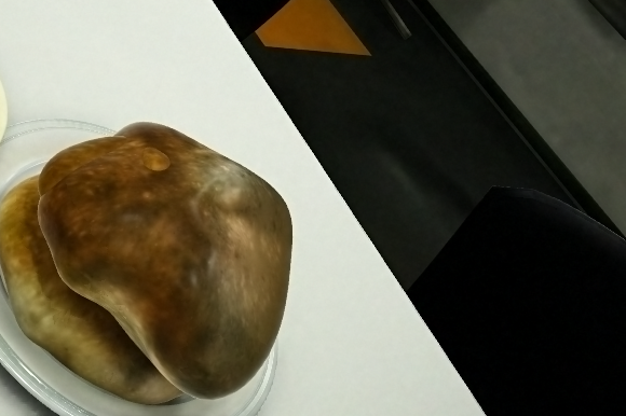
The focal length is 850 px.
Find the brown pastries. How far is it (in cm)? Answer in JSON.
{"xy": [135, 254], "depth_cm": 33.7}
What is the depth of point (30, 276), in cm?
36.4
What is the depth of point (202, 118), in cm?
58.0
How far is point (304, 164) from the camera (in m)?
0.62
